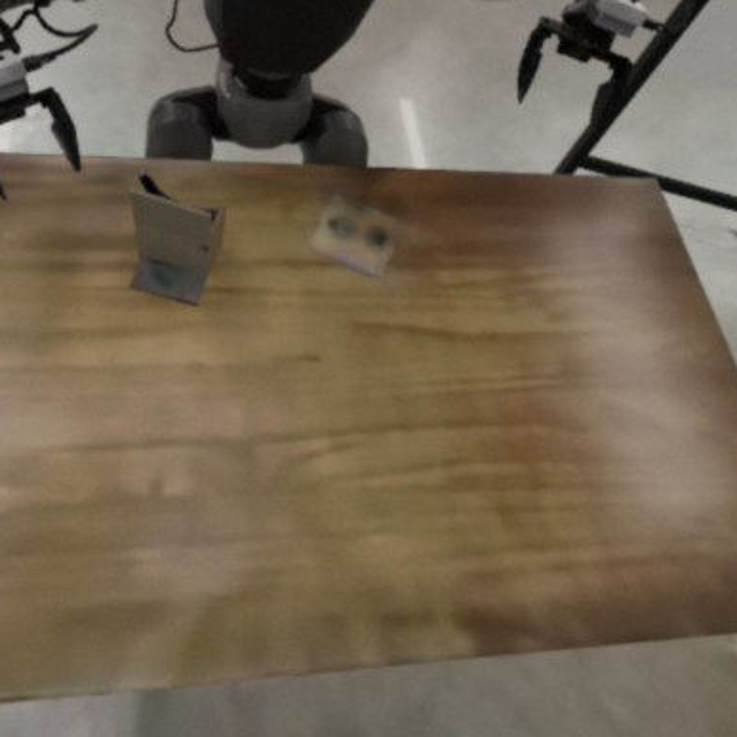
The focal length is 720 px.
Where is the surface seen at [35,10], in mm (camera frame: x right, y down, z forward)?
(-339, -365, 676)

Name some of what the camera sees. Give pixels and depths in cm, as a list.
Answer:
- open grey box (187, 239): 71.2 cm

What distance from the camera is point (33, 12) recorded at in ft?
2.219

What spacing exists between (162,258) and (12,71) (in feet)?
0.847

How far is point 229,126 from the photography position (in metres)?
0.968

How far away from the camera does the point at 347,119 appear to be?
40.36 inches

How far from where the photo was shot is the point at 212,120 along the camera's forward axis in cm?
98.6

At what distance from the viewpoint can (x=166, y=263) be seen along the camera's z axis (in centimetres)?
79.4

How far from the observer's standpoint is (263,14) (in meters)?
0.761

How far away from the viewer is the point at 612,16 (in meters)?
0.708

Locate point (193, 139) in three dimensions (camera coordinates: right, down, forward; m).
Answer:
(-0.243, -0.317, 0.955)

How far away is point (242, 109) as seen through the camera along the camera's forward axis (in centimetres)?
94.1

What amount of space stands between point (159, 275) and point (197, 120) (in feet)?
0.949
